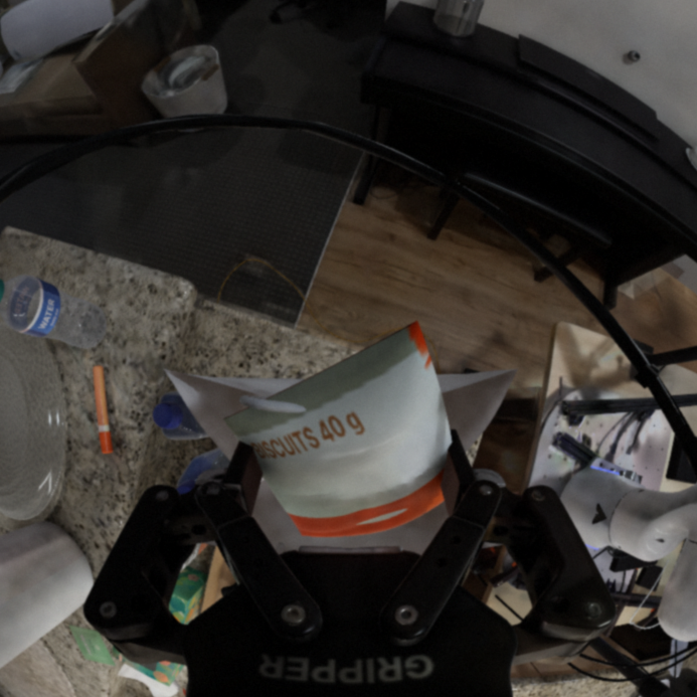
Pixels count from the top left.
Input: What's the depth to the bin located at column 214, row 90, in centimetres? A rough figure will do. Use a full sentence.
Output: From the viewpoint of this photo, the bin located at column 214, row 90 is 138 cm away.
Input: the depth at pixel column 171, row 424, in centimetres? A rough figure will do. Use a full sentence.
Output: Along the camera's viewing axis, pixel column 171, row 424 is 35 cm out.
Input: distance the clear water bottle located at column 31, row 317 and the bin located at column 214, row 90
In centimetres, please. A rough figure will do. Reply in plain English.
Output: Straight-line distance, the clear water bottle located at column 31, row 317 to the bin located at column 214, row 90: 169 cm.
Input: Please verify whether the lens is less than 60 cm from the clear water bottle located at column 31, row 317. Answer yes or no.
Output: Yes
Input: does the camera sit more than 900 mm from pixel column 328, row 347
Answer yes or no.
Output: No
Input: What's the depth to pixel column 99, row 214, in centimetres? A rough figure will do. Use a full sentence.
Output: Looking through the camera, pixel column 99, row 214 is about 148 cm away.
